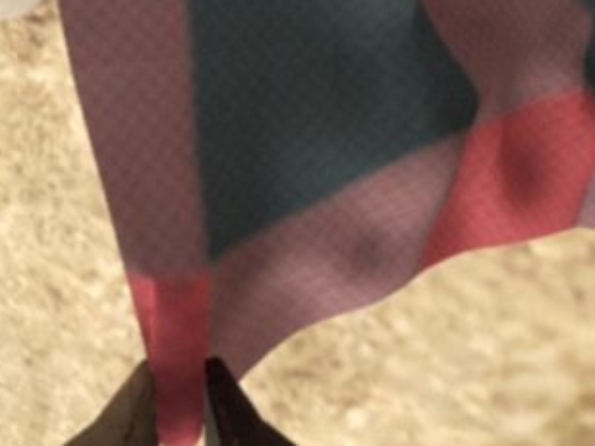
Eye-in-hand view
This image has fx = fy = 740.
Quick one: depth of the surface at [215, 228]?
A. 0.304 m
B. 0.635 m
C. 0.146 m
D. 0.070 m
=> C
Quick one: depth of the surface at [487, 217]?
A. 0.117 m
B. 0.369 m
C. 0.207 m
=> C
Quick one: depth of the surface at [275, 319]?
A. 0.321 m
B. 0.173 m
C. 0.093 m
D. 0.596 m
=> B
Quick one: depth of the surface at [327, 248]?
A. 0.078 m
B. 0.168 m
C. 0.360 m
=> B
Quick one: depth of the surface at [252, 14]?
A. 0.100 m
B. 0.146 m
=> B
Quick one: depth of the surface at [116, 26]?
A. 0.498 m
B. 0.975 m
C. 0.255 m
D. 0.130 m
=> D
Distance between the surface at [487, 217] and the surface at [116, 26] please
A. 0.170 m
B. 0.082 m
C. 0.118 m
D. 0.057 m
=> C
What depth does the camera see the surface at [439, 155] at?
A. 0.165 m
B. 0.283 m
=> A
